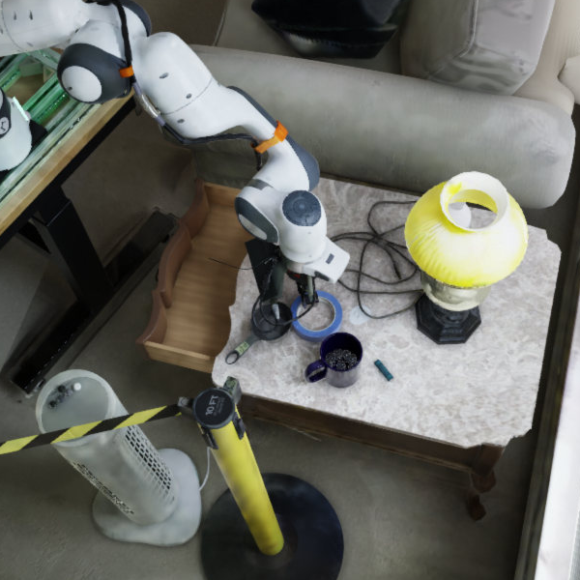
I want to know how far the yellow lamp shade seen at column 453, row 243 is from pixel column 363, row 103. (Unit: m)
That's roughly 0.6m.

The tower fan seen at column 137, row 503 from the blue tape roll seen at column 303, row 333, distance in m?
Roughly 0.5m in a straight line.

Report the depth difference of the yellow barricade post seen at column 271, row 557 with respect to the yellow lamp shade seen at column 453, row 243. (Unit: m)
The gap is 0.7m.

How far away from the viewer does pixel column 363, row 103 sit in m?
It's about 2.0m away.

